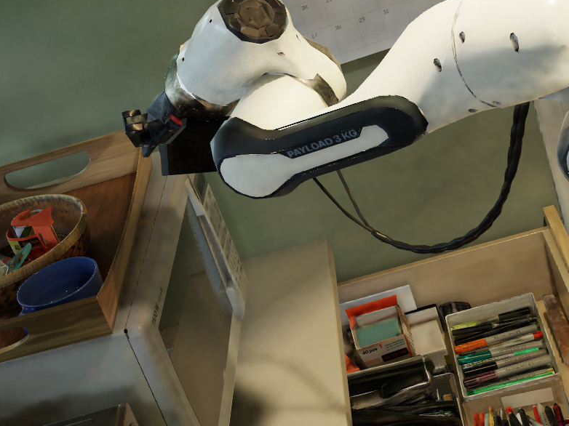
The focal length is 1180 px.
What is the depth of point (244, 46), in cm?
119.9
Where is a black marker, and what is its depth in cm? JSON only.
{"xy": [490, 326], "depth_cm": 194.5}
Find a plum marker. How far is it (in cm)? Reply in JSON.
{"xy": [479, 379], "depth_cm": 183.3}
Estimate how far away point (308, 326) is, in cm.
184.5
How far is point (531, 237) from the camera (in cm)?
198.6
